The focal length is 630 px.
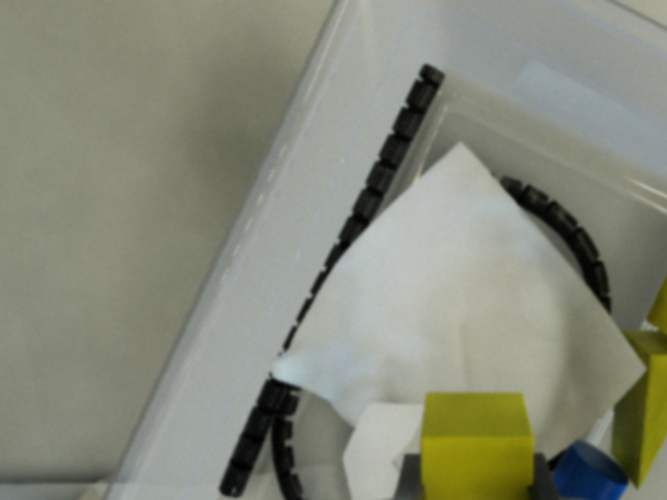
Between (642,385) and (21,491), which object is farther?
(21,491)

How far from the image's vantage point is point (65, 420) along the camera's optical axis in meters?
0.327

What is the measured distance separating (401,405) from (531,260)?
9.0cm

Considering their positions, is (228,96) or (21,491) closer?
(228,96)

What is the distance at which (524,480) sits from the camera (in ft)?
0.528

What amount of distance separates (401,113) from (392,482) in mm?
167

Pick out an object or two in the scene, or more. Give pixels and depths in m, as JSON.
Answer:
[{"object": "white napkin", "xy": [474, 328], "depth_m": 0.276}, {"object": "black segmented tube", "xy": [539, 201], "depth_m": 0.256}, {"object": "black segmented rod", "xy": [406, 127], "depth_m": 0.260}]

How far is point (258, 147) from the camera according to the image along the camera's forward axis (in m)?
0.290

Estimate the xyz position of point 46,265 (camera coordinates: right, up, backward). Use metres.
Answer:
(-0.123, -0.005, -0.315)

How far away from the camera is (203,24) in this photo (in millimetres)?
285

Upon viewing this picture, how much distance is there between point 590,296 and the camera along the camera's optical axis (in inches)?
9.55

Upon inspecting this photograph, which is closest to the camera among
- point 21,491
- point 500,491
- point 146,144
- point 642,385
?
point 500,491

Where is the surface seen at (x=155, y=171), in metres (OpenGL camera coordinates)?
(-0.075, 0.036, -0.300)

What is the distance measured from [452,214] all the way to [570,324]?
0.222 ft

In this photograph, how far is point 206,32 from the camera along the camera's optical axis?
28.5 centimetres

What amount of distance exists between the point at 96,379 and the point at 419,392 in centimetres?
14.8

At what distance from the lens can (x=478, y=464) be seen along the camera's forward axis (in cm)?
16.3

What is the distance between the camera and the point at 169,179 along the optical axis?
0.982 feet
